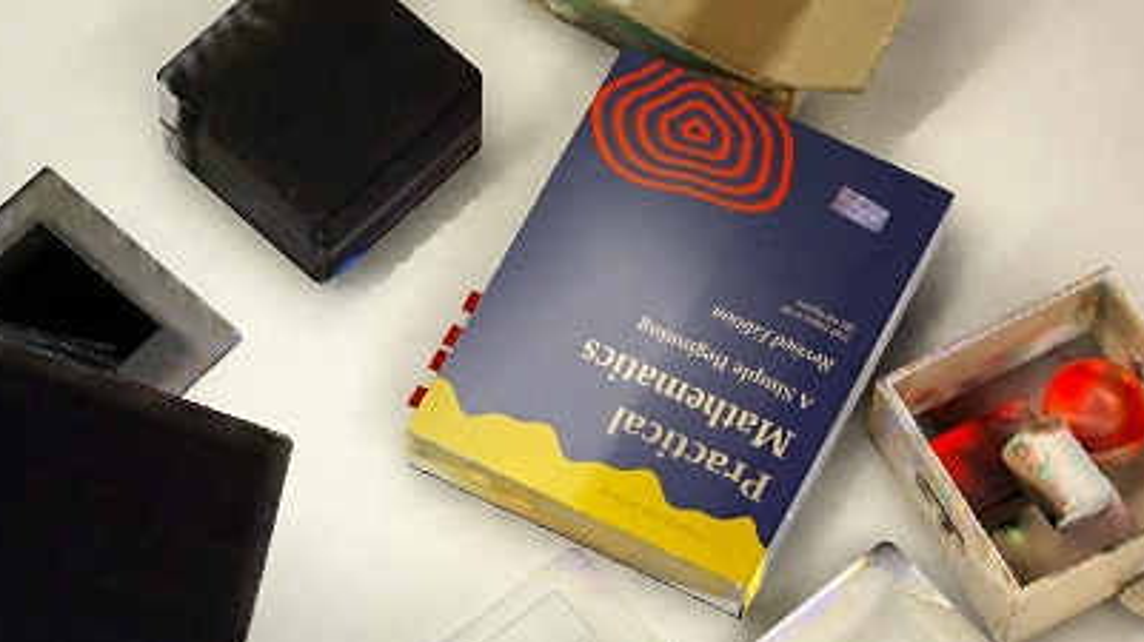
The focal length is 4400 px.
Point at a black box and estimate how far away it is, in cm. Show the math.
Pixel: (300, 121)
Endpoints: (225, 13), (417, 204)
Size in pixels = √((417 - 225)² + (204 - 13)²) = 271 px
Actual size ≈ 13.4 cm
Distance = focal length × actual size / size in pixels = 4400 × 13.4 / 271 = 217.6 cm
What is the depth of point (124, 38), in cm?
224.6
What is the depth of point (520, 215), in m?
2.21
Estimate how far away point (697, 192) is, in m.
2.17
